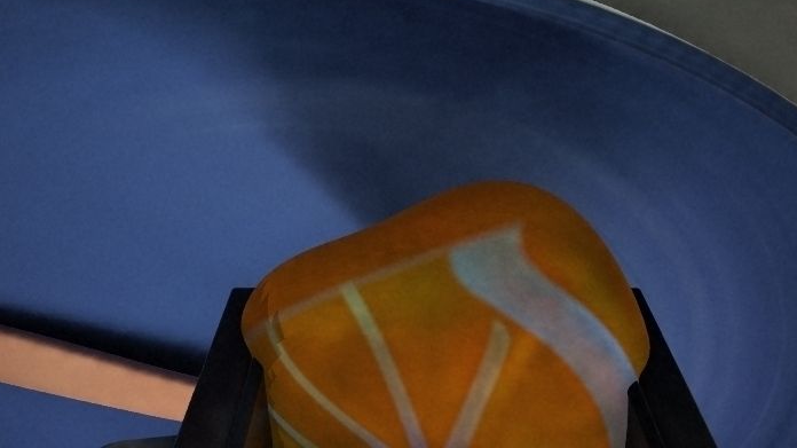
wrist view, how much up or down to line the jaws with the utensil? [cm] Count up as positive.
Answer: -3.9
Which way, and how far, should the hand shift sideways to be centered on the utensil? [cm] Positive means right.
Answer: -8.9
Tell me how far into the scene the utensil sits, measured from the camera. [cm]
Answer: 16.9
